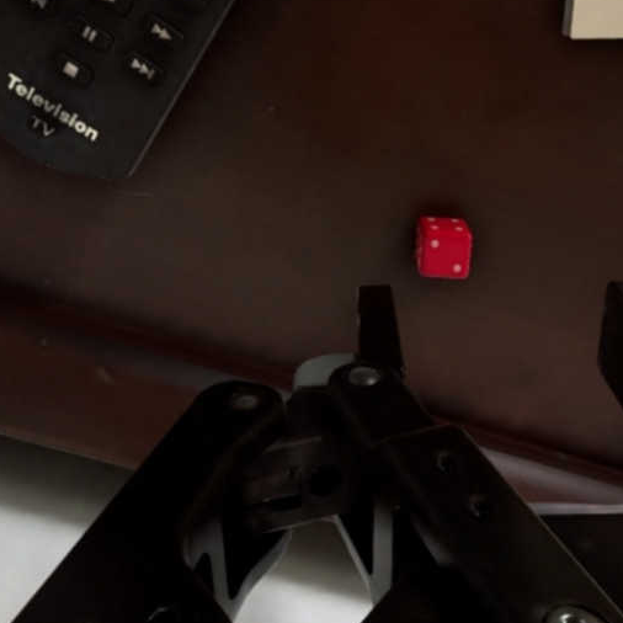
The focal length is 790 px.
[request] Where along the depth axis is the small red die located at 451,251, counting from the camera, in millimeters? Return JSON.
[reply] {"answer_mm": 227}
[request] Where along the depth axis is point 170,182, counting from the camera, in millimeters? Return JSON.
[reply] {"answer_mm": 234}
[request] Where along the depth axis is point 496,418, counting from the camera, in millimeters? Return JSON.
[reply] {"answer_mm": 268}
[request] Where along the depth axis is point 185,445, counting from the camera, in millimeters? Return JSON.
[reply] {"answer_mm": 110}
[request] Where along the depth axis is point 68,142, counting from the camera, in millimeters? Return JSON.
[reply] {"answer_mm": 203}
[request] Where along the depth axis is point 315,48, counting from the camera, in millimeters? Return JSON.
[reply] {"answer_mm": 218}
